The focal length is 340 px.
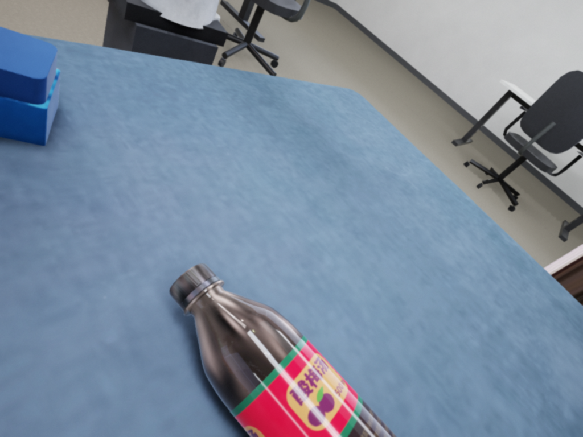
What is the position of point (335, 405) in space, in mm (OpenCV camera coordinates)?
(24, 103, 190)

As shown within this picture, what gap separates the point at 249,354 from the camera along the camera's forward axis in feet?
0.633

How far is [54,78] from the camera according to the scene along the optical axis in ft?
0.969

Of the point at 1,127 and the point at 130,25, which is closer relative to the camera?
the point at 1,127

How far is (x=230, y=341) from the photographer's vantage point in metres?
0.197

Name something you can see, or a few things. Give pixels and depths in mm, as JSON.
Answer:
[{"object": "dark drink bottle", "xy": [251, 343], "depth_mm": 196}]

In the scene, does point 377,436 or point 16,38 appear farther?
point 16,38

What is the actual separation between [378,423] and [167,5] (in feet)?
1.984

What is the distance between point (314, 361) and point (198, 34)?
58.0 cm

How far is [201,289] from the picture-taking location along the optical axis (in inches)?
8.59

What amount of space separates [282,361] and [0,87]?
0.905 feet

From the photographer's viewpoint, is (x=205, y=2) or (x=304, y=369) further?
(x=205, y=2)

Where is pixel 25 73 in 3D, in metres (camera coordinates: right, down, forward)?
(-0.192, -0.105, 0.249)

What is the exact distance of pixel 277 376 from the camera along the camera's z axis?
0.621 ft

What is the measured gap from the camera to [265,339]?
0.198 metres

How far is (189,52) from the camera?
59.3 centimetres

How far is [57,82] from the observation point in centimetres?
30.0

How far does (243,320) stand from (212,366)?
0.100ft
